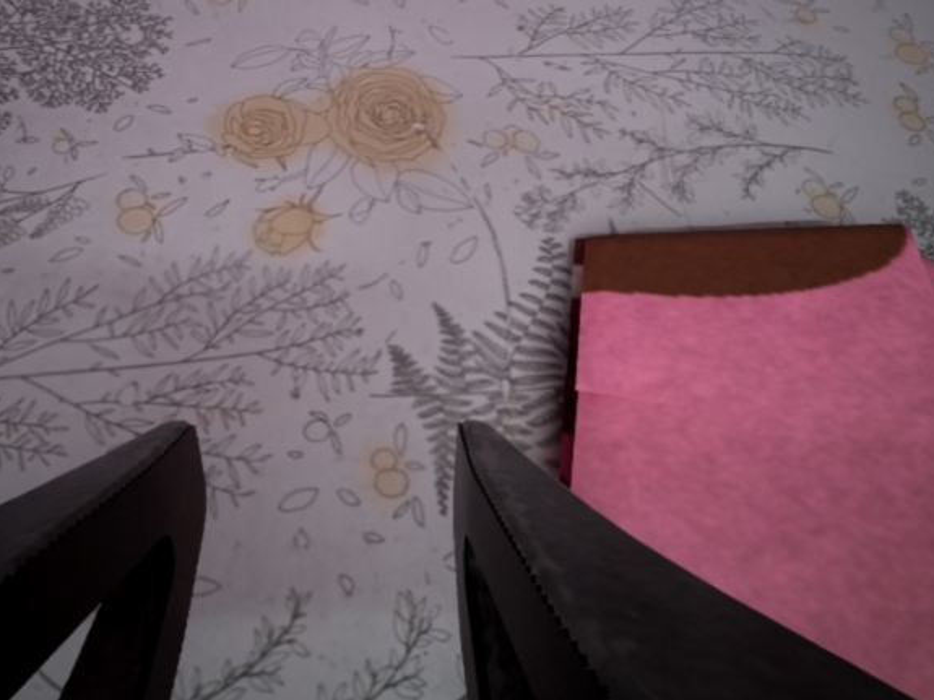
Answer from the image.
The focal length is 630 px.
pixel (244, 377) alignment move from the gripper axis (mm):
32 to the left, then 37 down
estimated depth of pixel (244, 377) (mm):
176
